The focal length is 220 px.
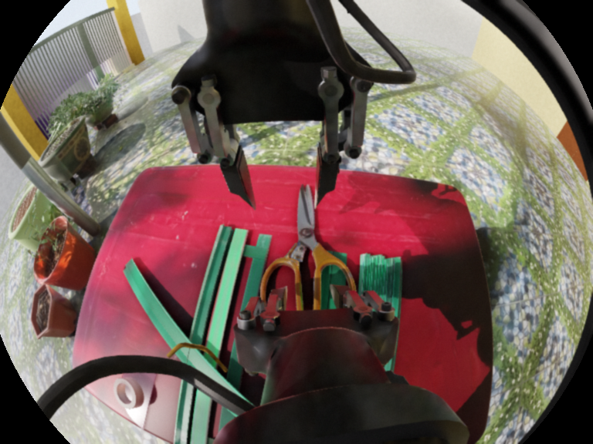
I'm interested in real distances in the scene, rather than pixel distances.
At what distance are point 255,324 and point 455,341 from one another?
0.250 m

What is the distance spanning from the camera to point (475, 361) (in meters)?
0.171

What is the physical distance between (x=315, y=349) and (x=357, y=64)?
89 millimetres

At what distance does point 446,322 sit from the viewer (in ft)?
0.671

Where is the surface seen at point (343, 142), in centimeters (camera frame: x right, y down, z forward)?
(2.7, -4.5, 11.8)

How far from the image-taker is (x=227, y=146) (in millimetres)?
110

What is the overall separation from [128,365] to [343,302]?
0.474 feet

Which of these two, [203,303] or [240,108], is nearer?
[240,108]

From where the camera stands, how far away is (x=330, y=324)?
0.356ft

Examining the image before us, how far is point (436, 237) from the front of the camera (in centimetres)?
26.5

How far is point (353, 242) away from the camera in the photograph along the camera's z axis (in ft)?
0.876

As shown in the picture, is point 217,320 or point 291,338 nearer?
point 291,338

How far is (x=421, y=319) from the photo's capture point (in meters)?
0.211

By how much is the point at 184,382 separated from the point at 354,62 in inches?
11.42

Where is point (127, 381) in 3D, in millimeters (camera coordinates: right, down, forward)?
(-203, 191, 154)

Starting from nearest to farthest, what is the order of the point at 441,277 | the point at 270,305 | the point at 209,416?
the point at 270,305 → the point at 209,416 → the point at 441,277

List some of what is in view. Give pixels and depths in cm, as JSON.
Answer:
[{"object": "tape roll", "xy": [134, 391], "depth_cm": 14.9}, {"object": "long green strip", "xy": [158, 319], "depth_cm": 21.1}, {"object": "light green strip", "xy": [226, 289], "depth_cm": 23.4}, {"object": "scissors", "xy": [306, 237], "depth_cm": 26.1}]

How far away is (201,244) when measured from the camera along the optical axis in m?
0.271
